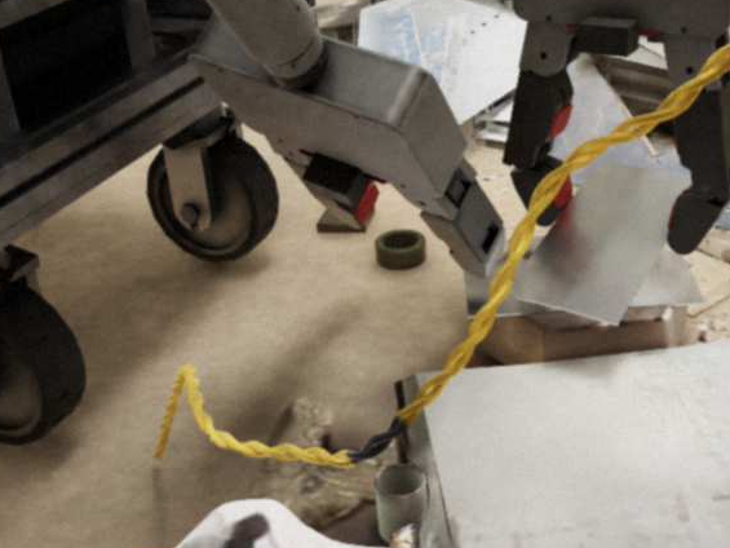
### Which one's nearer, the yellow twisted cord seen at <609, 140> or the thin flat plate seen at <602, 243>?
The yellow twisted cord

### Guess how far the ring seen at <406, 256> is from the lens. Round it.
111 cm

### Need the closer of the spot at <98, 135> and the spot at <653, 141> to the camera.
The spot at <98, 135>

